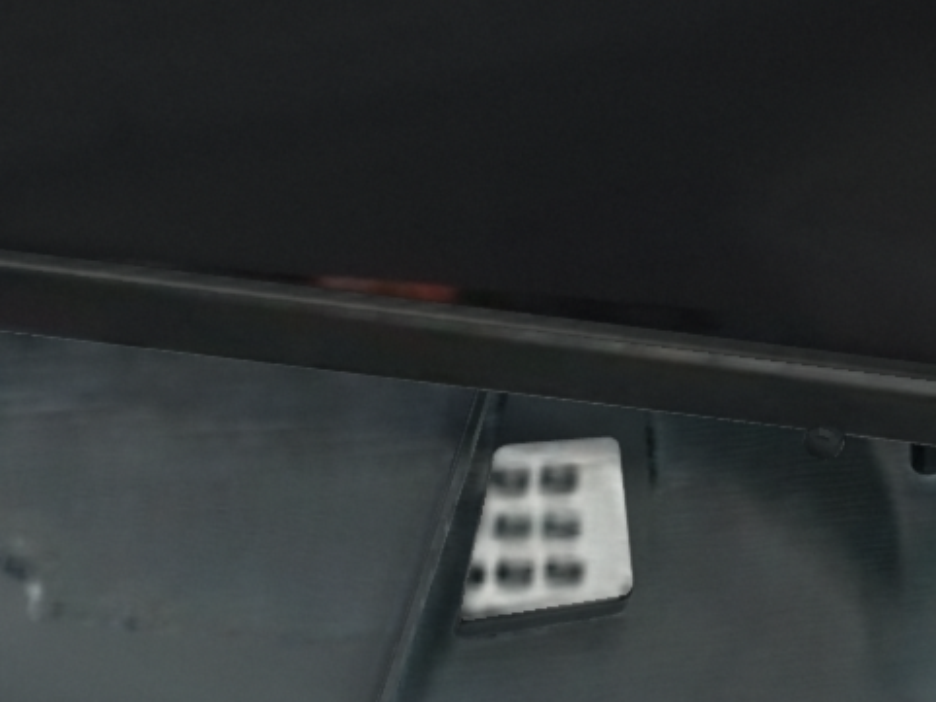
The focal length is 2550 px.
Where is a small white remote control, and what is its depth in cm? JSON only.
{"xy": [547, 568], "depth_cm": 53.7}
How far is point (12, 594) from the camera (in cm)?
53.2
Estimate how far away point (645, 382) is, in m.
0.483
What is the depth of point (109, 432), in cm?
55.7
